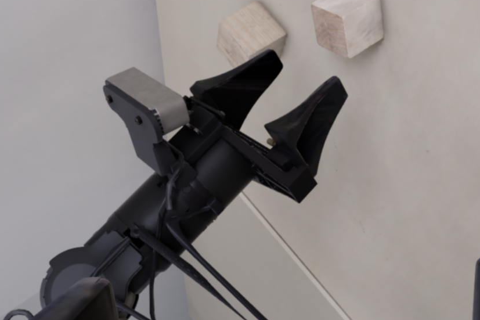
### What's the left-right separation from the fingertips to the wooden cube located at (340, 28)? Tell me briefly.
About 3.8 centimeters right, I think.

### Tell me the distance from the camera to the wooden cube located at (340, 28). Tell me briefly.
Looks like 48.3 centimeters.

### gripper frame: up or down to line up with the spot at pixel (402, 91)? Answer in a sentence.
It's down.

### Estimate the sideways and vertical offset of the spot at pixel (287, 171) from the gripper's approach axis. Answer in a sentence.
You'd move 0.3 centimeters left and 9.6 centimeters down.

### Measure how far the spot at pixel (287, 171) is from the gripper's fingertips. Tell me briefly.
Looks like 31.7 centimeters.

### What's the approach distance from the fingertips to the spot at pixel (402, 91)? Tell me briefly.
Roughly 41.4 centimeters.

